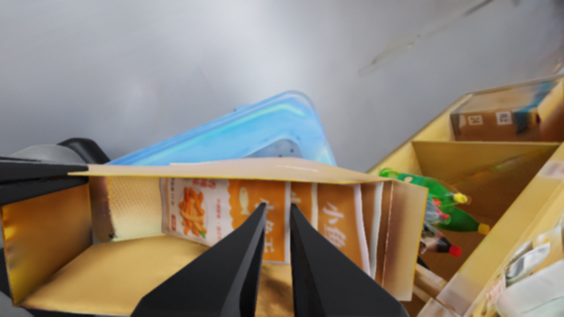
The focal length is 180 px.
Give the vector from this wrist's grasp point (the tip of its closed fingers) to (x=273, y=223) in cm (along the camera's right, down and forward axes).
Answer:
(-0.3, 0.9, 0.2)

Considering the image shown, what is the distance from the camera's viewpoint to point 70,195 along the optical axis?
124 millimetres

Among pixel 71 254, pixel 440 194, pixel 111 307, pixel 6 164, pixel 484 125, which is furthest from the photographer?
pixel 484 125

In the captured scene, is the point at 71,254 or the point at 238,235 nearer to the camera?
the point at 238,235

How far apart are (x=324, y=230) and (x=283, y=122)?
0.411ft

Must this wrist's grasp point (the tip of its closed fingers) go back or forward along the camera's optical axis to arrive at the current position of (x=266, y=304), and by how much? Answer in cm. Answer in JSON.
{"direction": "back", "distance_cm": 1.7}

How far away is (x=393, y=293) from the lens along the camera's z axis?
100mm

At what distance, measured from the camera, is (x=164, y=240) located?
152 millimetres

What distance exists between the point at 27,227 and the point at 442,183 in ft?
2.863

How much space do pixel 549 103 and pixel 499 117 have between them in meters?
0.142

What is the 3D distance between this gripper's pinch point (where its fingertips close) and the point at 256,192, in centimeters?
1.8

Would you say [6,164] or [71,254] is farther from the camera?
[71,254]

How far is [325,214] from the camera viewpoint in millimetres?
109

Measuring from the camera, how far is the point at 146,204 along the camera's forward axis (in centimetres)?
15.6

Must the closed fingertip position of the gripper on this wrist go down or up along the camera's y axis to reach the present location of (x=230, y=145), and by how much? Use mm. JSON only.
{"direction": "up", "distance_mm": 47}

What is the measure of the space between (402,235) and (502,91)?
54.96 inches

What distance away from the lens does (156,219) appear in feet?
0.523

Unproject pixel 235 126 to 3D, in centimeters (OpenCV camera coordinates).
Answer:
(-4.7, -3.2, 18.0)

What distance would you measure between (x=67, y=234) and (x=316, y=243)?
0.172 meters

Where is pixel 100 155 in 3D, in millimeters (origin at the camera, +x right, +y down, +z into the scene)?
(-437, -8, 426)

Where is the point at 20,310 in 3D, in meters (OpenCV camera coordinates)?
(-0.473, 0.276, 0.321)

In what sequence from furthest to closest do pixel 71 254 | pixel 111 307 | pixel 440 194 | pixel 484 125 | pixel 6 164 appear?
pixel 484 125, pixel 440 194, pixel 71 254, pixel 111 307, pixel 6 164

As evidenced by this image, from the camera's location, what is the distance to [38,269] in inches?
4.07

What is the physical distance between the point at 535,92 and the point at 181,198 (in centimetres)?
138.7

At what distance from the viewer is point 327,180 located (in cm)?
8.5

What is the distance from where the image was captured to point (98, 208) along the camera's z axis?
5.68 inches

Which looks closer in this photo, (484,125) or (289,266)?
(289,266)
